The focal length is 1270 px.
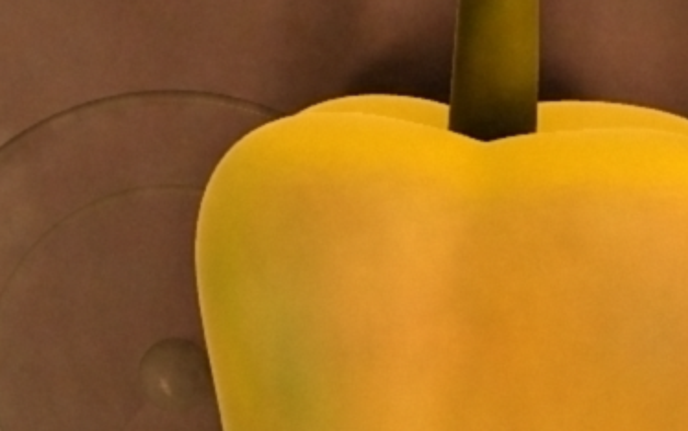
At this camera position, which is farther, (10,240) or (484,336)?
(10,240)

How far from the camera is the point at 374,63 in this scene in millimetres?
127

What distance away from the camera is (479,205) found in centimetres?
8.7

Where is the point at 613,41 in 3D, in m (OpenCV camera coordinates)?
(0.027, -0.017, 0.125)

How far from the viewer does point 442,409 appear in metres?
0.088

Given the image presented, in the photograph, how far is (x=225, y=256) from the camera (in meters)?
0.092

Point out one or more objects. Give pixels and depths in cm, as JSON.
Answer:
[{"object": "yellow bell pepper", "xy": [481, 343], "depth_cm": 8.5}]

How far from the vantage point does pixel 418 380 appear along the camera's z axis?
3.41 inches

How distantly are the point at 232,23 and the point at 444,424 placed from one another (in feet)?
0.179

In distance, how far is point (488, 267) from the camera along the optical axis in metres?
0.085

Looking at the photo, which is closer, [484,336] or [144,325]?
[484,336]

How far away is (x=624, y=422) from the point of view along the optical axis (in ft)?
0.280

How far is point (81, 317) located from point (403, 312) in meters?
0.055

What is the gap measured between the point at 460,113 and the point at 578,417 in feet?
0.093

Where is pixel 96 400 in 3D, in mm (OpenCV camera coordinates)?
(-25, 19, 132)

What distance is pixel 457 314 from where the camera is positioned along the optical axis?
86 millimetres
